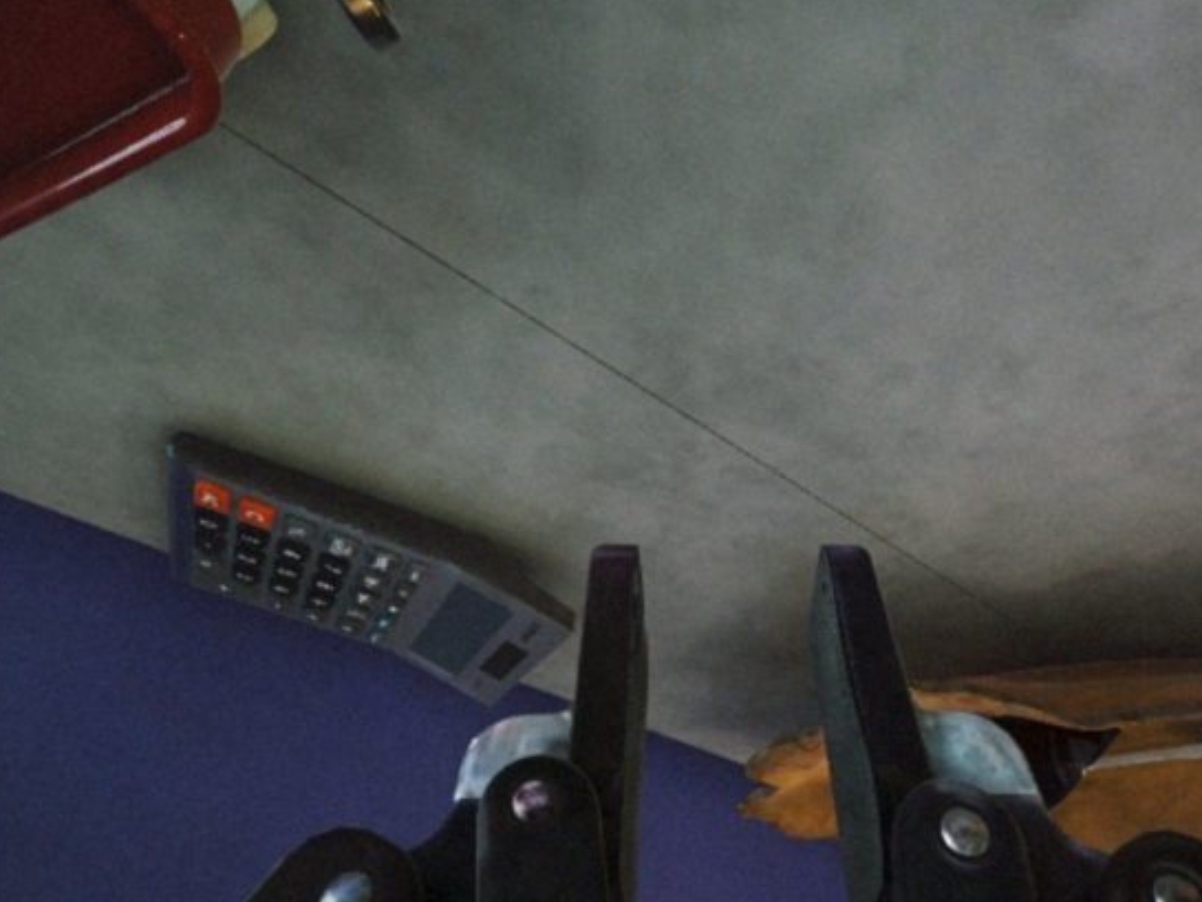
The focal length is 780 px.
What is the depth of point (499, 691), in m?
0.332
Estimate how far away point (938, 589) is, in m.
0.280
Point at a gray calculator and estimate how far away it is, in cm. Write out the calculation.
Pixel: (411, 578)
Endpoints: (167, 492), (555, 649)
Size in the image = √((555 − 167)² + (649 − 492)²) = 419 px
Actual size ≈ 14.0 cm
Depth = focal length × actual size / size in the image = 780 × 14.0 / 419 = 26.1 cm
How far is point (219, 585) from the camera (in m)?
0.306
